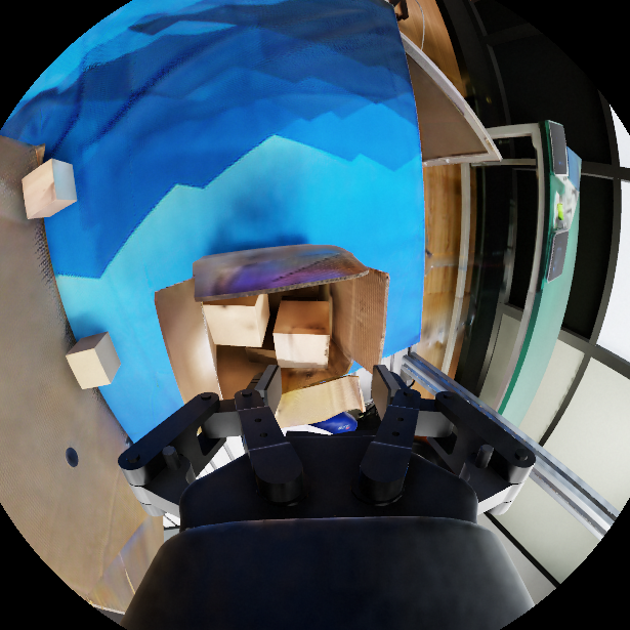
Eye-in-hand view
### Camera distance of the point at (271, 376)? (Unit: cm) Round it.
~13 cm

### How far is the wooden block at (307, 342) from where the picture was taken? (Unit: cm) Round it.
~22 cm

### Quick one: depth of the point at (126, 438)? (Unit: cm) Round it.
~28 cm

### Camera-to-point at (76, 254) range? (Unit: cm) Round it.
~20 cm

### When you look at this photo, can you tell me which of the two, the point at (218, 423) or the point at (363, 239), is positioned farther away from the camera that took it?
The point at (363, 239)

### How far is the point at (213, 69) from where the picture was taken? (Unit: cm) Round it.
~18 cm

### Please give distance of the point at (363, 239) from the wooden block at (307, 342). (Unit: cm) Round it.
~18 cm

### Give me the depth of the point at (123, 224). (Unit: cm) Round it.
~21 cm

